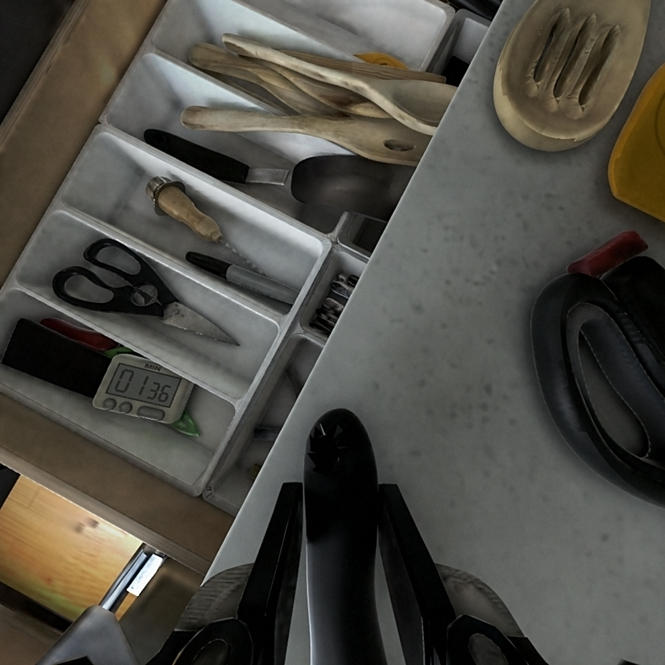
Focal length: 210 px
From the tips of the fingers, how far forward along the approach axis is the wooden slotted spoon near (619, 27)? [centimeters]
roughly 1.8 cm
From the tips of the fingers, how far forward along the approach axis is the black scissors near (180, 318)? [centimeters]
roughly 17.1 cm
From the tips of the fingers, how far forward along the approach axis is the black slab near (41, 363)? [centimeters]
roughly 15.4 cm
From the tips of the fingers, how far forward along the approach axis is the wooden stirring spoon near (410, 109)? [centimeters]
roughly 10.1 cm
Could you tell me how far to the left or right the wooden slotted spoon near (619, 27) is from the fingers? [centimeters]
right by 13.0 cm
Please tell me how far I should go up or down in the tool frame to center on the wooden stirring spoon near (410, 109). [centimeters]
up by 25.9 cm
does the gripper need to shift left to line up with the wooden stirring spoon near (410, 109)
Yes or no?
no
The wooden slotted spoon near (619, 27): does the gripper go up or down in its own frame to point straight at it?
up
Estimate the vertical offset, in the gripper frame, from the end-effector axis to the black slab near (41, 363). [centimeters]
up by 3.3 cm
